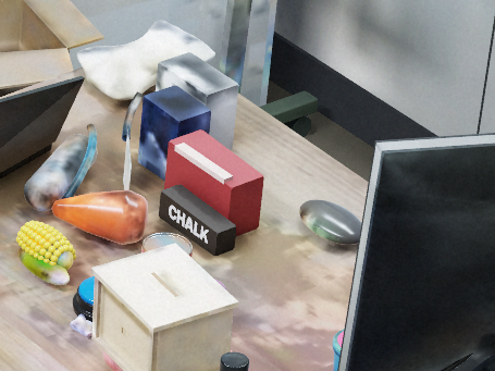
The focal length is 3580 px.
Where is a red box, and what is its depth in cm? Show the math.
Position in the image: (186, 159)
Edges: (167, 148), (260, 209)
Size in pixels = √((260 - 167)² + (209 - 148)²) = 111 px
Real size ≈ 15.7 cm
Distance = focal length × real size / size in pixels = 3580 × 15.7 / 111 = 506.4 cm
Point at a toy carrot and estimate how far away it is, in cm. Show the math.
Position in the image: (127, 221)
Edges: (58, 217), (147, 217)
Size in pixels = 147 - 58 = 89 px
Real size ≈ 12.3 cm
Distance = focal length × real size / size in pixels = 3580 × 12.3 / 89 = 494.8 cm
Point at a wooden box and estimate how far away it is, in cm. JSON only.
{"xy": [160, 344], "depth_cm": 449.3}
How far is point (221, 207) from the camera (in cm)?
495.2
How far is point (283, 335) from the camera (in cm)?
479.1
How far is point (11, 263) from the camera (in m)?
4.846
